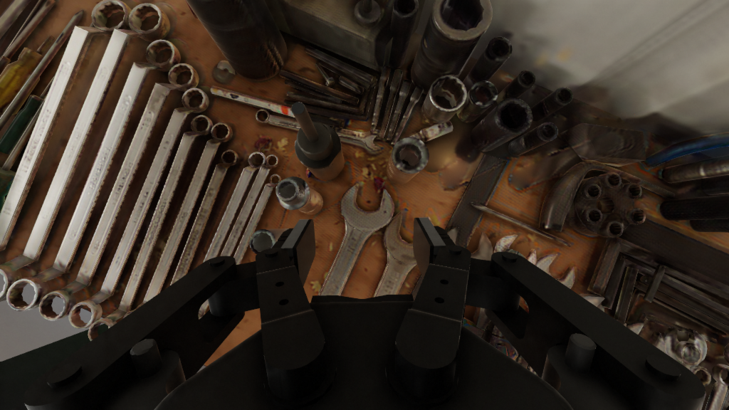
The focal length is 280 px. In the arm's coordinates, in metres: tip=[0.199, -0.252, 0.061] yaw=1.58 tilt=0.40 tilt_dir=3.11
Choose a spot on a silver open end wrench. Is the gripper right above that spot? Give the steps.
Silver open end wrench: pixel (354, 237)
Going straight down, the gripper lands at: (362, 233)
Error right in the image ≈ -0.008 m
Error up in the image ≈ -0.004 m
Image right, in the arm's axes = (cos(yaw), sin(yaw)) = (cos(1.58), sin(1.58)) = (-0.009, 1.000)
Image up, in the arm's axes = (-sin(yaw), cos(yaw)) = (-1.000, -0.009)
Move = error right · image right + error up · image up = -0.008 · (-0.009, 1.000) + (-0.004) · (-1.000, -0.009) = (0.004, -0.008) m
Goal = tip + move = (0.199, -0.252) + (0.004, -0.008) = (0.203, -0.260) m
Length of the move = √(0.004² + (-0.008)²) = 0.009 m
Lined up (within 0.02 m)? 0.009 < 0.02, so yes
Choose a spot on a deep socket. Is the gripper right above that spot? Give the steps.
Deep socket: pixel (408, 164)
Going straight down, the gripper lands at: (362, 233)
Error right in the image ≈ 0.047 m
Error up in the image ≈ 0.067 m
Image right, in the arm's axes = (cos(yaw), sin(yaw)) = (cos(1.58), sin(1.58)) = (-0.009, 1.000)
Image up, in the arm's axes = (-sin(yaw), cos(yaw)) = (-1.000, -0.009)
Move = error right · image right + error up · image up = 0.047 · (-0.009, 1.000) + 0.067 · (-1.000, -0.009) = (-0.067, 0.046) m
Goal = tip + move = (0.199, -0.252) + (-0.067, 0.046) = (0.132, -0.206) m
Length of the move = √((-0.067)² + 0.046²) = 0.081 m
Lined up (within 0.02 m)? 0.081 ≥ 0.02, so no
